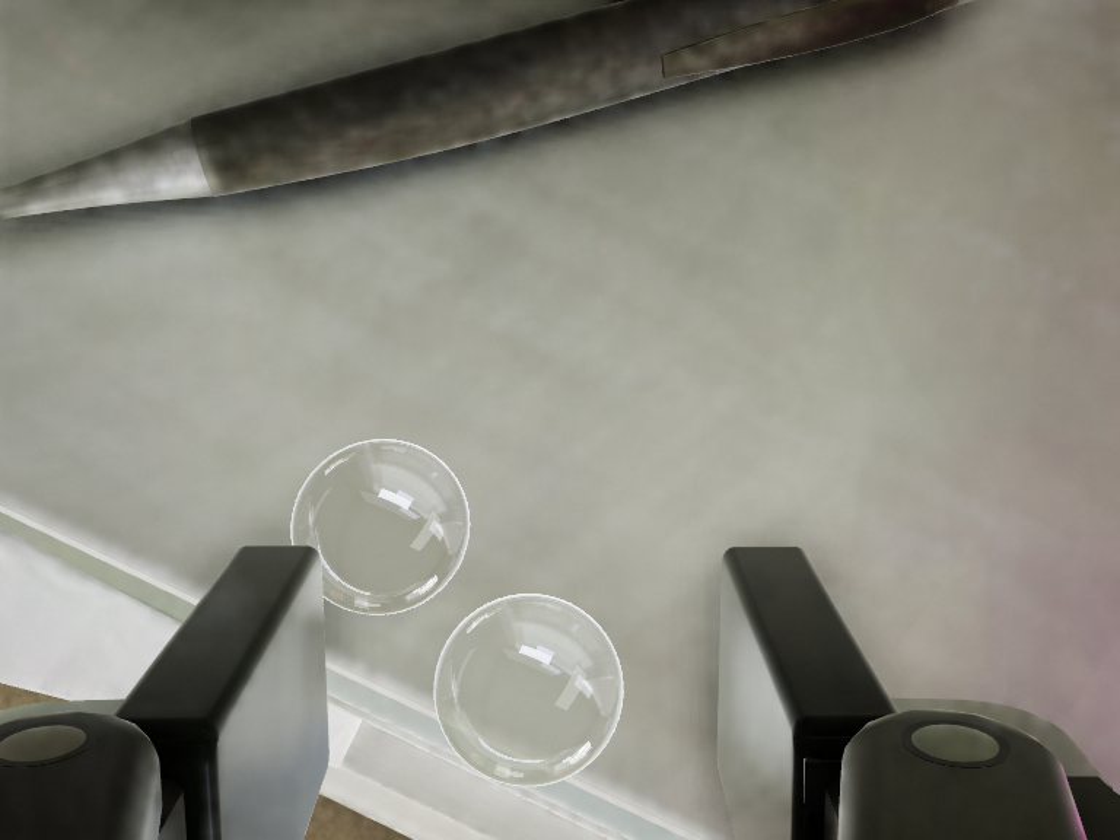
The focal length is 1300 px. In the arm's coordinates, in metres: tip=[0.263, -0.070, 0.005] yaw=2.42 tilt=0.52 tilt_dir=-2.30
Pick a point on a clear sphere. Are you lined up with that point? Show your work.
Clear sphere: pixel (537, 652)
Spot straight below the gripper: (526, 673)
Offset right in the picture ≈ 0.001 m
Offset up in the picture ≈ 0.002 m
Picture right, in the arm's axes = (cos(yaw), sin(yaw)) = (cos(2.42), sin(2.42)) = (-0.751, 0.661)
Picture up, in the arm's axes = (-sin(yaw), cos(yaw)) = (-0.661, -0.751)
Move = offset right * picture right + offset up * picture up = 0.001 * (-0.751, 0.661) + 0.002 * (-0.661, -0.751) = (-0.002, -0.001) m
Target = tip + move = (0.263, -0.070) + (-0.002, -0.001) = (0.261, -0.071) m
Length of the move = sqrt((-0.002)^2 + (-0.001)^2) = 0.002 m
Lined up (within 0.02 m)? 0.002 < 0.02, so yes
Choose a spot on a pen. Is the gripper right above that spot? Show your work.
Pen: pixel (699, 35)
Spot straight below the gripper: (526, 673)
Offset right in the picture ≈ 0.020 m
Offset up in the picture ≈ 0.072 m
Picture right, in the arm's axes = (cos(yaw), sin(yaw)) = (cos(2.42), sin(2.42)) = (-0.751, 0.661)
Picture up, in the arm's axes = (-sin(yaw), cos(yaw)) = (-0.661, -0.751)
Move = offset right * picture right + offset up * picture up = 0.020 * (-0.751, 0.661) + 0.072 * (-0.661, -0.751) = (-0.063, -0.041) m
Target = tip + move = (0.263, -0.070) + (-0.063, -0.041) = (0.200, -0.111) m
Length of the move = sqrt((-0.063)^2 + (-0.041)^2) = 0.075 m
Lined up (within 0.02 m)? 0.075 >= 0.02, so no
